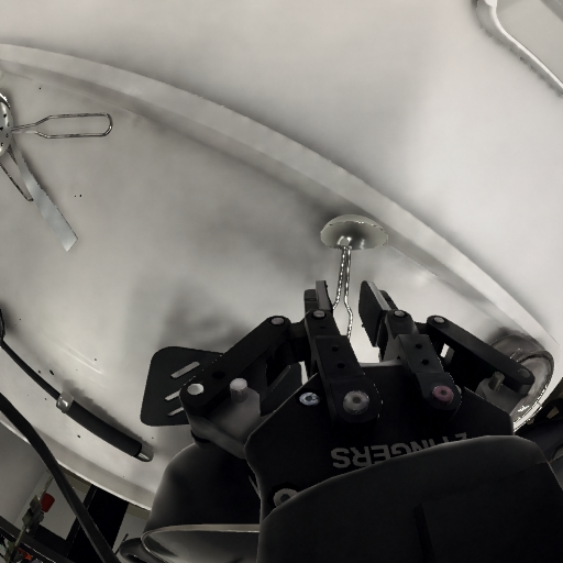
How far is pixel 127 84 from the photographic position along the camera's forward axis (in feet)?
0.39

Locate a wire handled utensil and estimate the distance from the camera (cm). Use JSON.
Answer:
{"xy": [3, 111], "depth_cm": 12.4}

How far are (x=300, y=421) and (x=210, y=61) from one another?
18.8cm

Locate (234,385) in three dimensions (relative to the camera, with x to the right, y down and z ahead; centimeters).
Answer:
(-1.4, 3.2, 8.6)

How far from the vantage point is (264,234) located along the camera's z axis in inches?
6.76

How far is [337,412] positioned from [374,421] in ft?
0.03

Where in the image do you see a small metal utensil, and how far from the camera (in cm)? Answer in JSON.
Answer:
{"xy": [357, 225], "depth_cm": 16.3}

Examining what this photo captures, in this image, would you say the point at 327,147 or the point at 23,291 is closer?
the point at 327,147

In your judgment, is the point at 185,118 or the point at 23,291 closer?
the point at 185,118

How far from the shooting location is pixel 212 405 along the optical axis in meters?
0.08

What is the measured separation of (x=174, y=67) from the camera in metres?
0.14

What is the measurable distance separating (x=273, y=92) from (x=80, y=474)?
46.3 centimetres

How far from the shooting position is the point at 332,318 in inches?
4.83

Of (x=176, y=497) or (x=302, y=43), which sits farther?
(x=176, y=497)

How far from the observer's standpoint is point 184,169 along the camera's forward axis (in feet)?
0.52

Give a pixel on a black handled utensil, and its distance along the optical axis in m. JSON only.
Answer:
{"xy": [111, 435], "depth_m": 0.225}

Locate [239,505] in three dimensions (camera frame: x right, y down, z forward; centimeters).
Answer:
(-2.6, 13.8, 14.2)

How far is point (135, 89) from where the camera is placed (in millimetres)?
119

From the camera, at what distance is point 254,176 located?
159 mm

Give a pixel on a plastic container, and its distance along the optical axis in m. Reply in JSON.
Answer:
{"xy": [489, 25], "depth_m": 0.107}

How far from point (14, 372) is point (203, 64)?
367 mm

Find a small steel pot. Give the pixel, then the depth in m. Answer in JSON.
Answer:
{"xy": [518, 350], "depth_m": 0.159}
